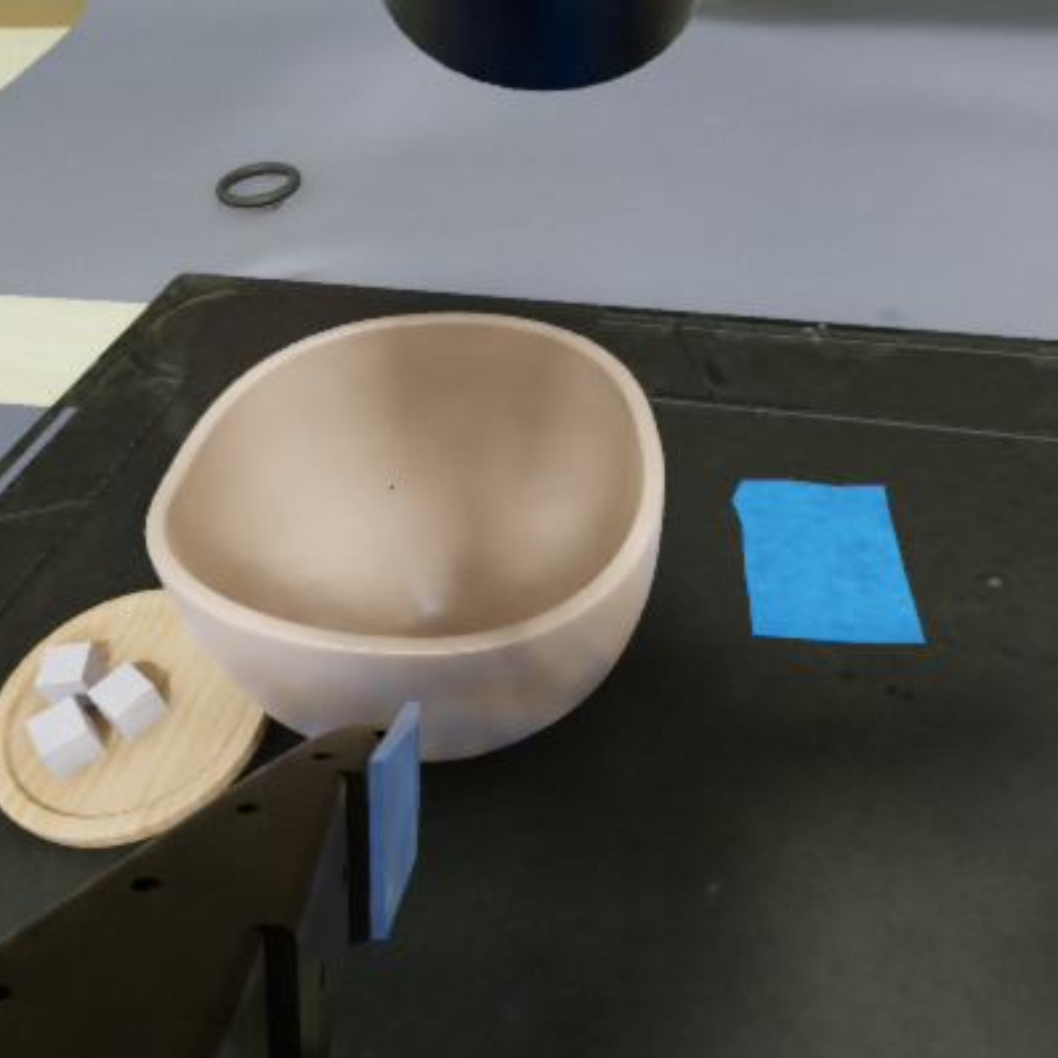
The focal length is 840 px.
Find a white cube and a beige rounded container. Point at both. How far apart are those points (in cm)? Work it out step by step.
White cube: at (131, 692), depth ~ 17.2 cm
Beige rounded container: at (447, 554), depth ~ 18.6 cm
Offset across the image ~ 7.0 cm
Depth offset = 18.6 - 17.2 = 1.4 cm
Total distance = sqrt(offset across the image**2 + depth offset**2) = sqrt(7.0**2 + 1.4**2) = 7.1 cm
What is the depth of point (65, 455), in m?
0.25
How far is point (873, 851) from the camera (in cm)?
15.0
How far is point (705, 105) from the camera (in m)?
0.39
